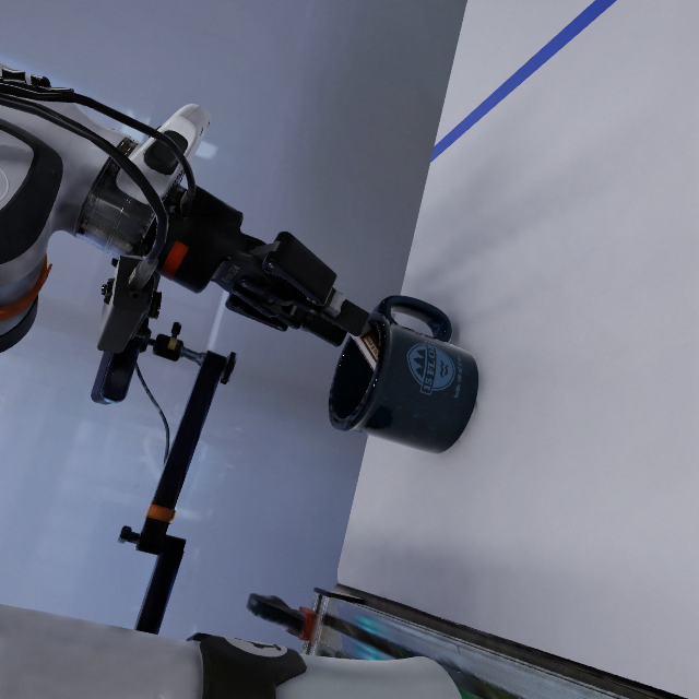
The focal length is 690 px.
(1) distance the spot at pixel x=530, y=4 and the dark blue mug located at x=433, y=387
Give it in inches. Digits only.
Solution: 17.5
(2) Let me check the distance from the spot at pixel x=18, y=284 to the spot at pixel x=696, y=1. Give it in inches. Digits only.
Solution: 19.5
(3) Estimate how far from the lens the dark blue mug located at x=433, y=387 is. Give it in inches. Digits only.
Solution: 21.6
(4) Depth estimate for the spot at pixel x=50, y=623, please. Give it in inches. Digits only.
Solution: 12.7
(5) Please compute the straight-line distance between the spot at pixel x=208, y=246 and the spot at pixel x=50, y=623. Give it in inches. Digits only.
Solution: 11.1
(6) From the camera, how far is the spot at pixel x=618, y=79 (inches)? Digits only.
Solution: 20.7
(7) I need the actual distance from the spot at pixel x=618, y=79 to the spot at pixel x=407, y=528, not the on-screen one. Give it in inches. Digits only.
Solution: 15.7
